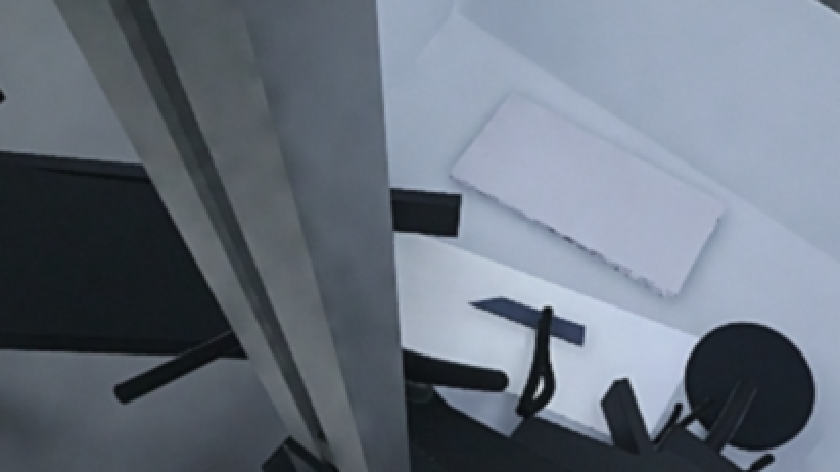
> Can you tell how far the dark flat pointed strip @ [489, 305] is from the camera (cm)? Return JSON.
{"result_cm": 41.1}
> What size is the flat rectangular slab @ [591, 170] along its longest edge (cm)? Return JSON.
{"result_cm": 14.7}
